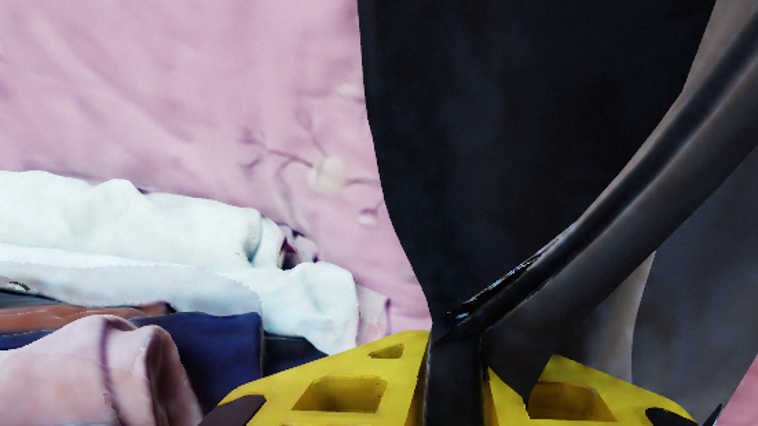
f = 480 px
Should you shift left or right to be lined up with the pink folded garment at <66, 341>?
left
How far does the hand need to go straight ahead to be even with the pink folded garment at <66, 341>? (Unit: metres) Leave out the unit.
0.075
